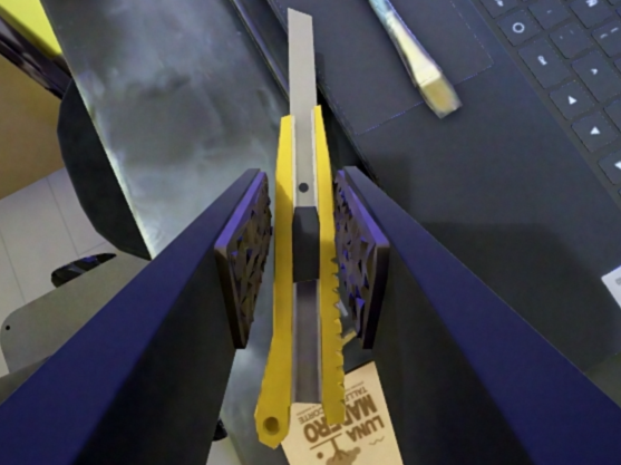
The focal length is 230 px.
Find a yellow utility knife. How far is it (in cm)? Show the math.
Pixel: (316, 296)
Edge pixels: (299, 12), (299, 402)
Size in the image = 402 - 12 = 390 px
Real size ≈ 14.3 cm
Depth = focal length × real size / size in the image = 230 × 14.3 / 390 = 8.4 cm
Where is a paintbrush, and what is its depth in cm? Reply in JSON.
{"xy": [421, 79], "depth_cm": 11.3}
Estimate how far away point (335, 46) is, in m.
0.120
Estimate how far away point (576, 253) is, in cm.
10.5
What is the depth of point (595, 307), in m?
0.102
